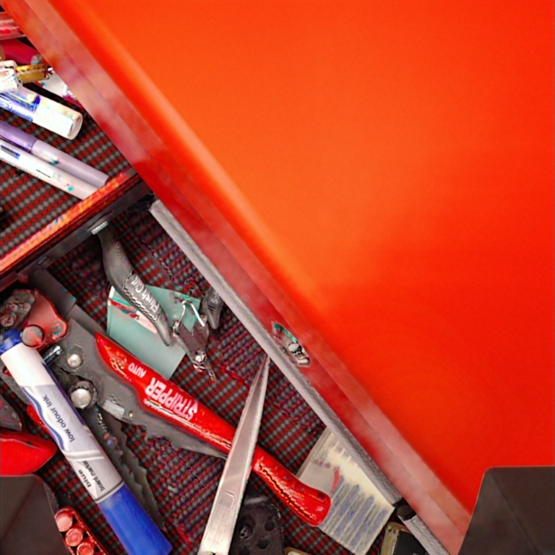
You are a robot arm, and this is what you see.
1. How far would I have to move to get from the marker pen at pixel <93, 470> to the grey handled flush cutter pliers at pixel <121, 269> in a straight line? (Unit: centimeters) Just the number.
10.0
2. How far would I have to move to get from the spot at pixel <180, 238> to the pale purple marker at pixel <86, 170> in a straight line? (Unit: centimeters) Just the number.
5.8
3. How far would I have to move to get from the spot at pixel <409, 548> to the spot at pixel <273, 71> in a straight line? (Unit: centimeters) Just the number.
25.4
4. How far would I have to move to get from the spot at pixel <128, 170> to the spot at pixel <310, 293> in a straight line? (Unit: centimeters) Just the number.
11.8
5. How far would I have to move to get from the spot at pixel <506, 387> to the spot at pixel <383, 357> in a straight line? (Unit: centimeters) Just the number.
4.1
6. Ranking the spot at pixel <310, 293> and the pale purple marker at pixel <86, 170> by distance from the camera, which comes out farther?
pale purple marker at pixel <86, 170>
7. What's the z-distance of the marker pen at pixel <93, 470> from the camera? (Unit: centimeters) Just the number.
27.9
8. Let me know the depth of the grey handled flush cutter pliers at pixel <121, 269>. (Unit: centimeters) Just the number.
31.6
